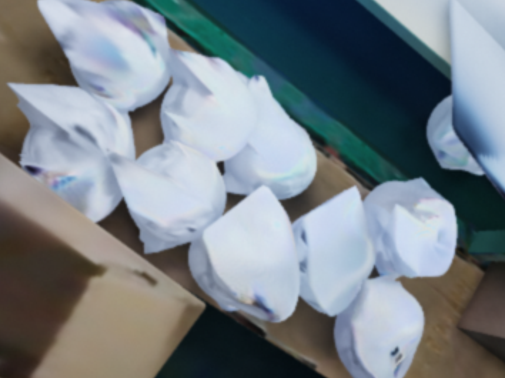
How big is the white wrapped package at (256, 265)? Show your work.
Actual size ≈ 17.8 cm
Edge pixels: (219, 218), (292, 312)
Size in pixels = √((292 − 219)² + (312 − 218)²) = 119 px
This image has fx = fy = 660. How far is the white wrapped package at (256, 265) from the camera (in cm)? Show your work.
Distance = focal length × actual size / size in pixels = 660 × 17.8 / 119 = 98.7 cm
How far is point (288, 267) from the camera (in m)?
0.99
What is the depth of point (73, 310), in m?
0.76
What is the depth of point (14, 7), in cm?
103.4
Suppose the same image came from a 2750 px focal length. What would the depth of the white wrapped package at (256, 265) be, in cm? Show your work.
Distance = focal length × actual size / size in pixels = 2750 × 17.8 / 119 = 411.3 cm
